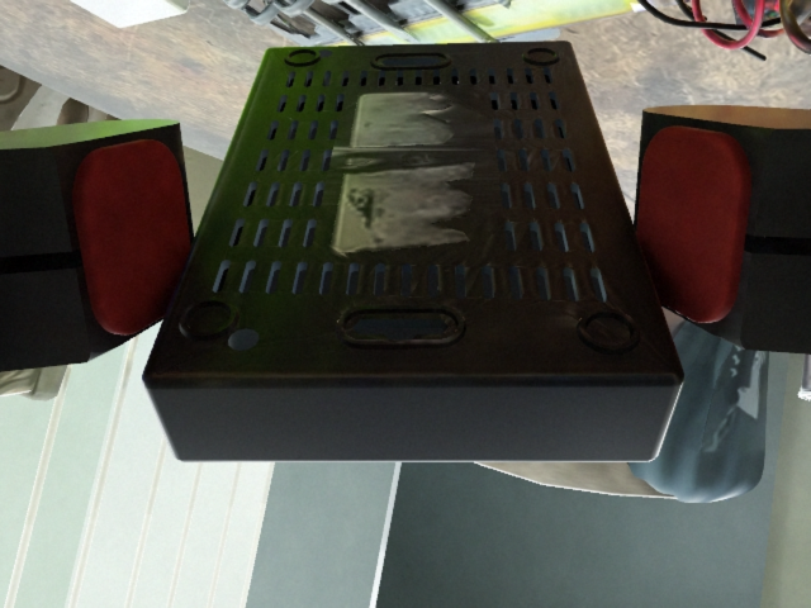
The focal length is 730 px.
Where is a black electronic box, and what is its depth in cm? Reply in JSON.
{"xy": [441, 232], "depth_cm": 15.2}
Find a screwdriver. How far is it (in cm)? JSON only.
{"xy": [363, 4], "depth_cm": 32.8}
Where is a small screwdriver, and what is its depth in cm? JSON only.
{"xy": [354, 42], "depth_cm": 36.9}
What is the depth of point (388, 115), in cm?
19.0
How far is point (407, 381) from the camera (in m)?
0.12
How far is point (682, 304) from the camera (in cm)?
13.8
